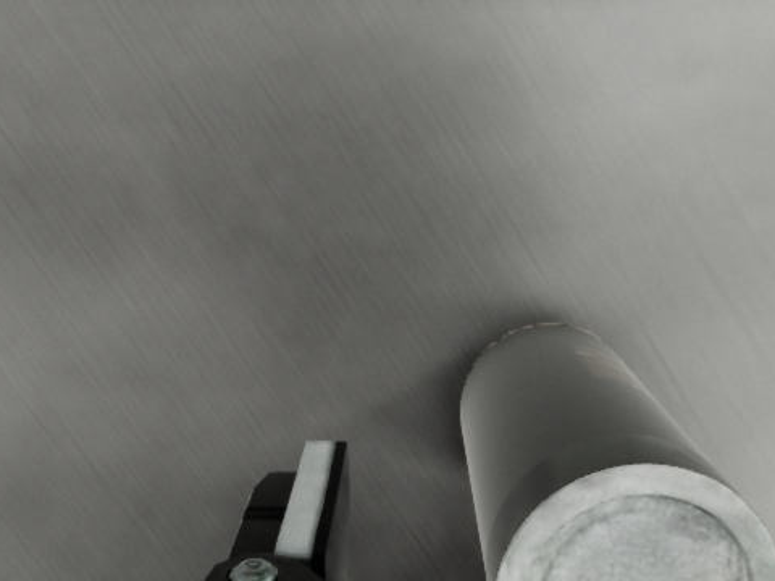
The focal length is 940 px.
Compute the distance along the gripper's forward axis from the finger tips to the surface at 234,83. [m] 0.058 m
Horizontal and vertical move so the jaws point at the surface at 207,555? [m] Left: 0.083 m / down: 0.050 m
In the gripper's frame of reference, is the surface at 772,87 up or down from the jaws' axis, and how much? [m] Up: 0.060 m
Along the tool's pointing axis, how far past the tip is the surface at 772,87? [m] 0.059 m
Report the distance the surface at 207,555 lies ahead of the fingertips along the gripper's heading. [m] 0.047 m
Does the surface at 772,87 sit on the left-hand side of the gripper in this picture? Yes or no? No
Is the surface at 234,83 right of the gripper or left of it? Left
